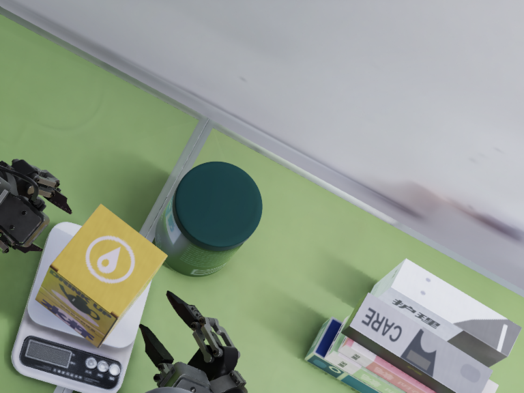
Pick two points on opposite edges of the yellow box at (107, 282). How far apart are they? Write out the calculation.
Real span ≈ 9.9 cm
Edge pixels: (63, 248), (134, 303)
Span in the image = √((134 − 63)² + (303 − 248)²) = 90 px
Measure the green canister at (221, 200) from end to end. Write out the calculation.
Real span ≈ 10.7 cm
Edge pixels: (185, 237), (248, 174)
Span in the image = √((248 − 185)² + (237 − 174)²) = 89 px
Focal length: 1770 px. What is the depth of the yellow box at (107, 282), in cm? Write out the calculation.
Depth = focal length × real span / span in the image = 1770 × 9.9 / 90 = 194.7 cm
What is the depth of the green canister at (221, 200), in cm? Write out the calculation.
Depth = focal length × real span / span in the image = 1770 × 10.7 / 89 = 212.8 cm
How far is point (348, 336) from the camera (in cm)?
208.7
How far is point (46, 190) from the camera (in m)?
1.952
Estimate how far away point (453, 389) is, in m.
2.062
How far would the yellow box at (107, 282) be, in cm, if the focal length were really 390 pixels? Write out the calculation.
Depth = focal length × real span / span in the image = 390 × 9.9 / 90 = 42.9 cm
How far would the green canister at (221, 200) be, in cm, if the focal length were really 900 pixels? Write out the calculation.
Depth = focal length × real span / span in the image = 900 × 10.7 / 89 = 108.2 cm
